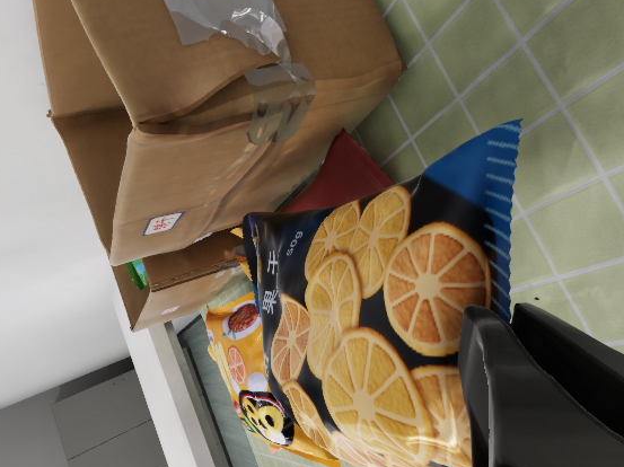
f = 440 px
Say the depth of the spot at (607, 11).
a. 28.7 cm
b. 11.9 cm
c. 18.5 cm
c

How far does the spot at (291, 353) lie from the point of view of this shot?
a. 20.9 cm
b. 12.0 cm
a

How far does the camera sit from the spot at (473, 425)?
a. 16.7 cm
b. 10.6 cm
b

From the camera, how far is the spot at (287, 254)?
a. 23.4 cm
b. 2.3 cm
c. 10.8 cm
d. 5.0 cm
a

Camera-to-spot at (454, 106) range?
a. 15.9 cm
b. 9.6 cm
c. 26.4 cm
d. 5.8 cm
c

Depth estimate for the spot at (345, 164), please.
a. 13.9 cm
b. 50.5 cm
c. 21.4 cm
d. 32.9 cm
d

